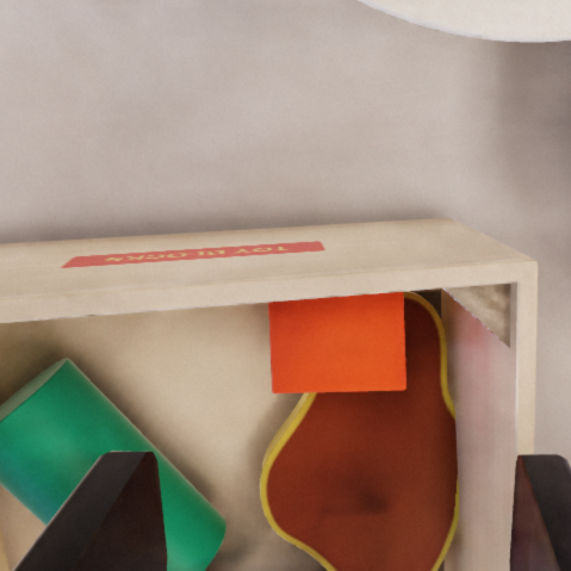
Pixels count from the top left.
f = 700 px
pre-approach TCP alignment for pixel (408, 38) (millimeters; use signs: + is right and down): [13, -69]
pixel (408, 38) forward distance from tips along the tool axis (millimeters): 102
